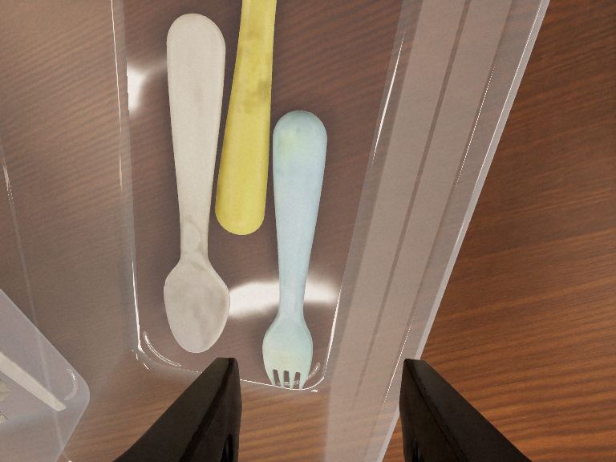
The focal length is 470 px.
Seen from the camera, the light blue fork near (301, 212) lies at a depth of 202 millimetres.
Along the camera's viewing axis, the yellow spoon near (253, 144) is 190 millimetres out.
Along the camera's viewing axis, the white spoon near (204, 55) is 173 millimetres out.
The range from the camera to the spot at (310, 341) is 236 millimetres.
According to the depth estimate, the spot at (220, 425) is 74 millimetres from the camera.
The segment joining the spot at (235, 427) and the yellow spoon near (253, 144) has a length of 126 millimetres.
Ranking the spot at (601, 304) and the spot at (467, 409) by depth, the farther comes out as the spot at (601, 304).
